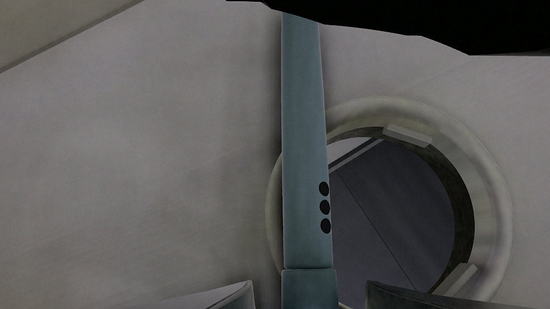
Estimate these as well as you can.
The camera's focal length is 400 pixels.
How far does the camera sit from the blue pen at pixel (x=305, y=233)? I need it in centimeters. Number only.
9.4
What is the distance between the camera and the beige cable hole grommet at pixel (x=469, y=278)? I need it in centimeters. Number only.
10.7
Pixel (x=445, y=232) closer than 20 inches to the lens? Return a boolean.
false
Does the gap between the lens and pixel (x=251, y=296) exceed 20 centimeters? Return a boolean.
false
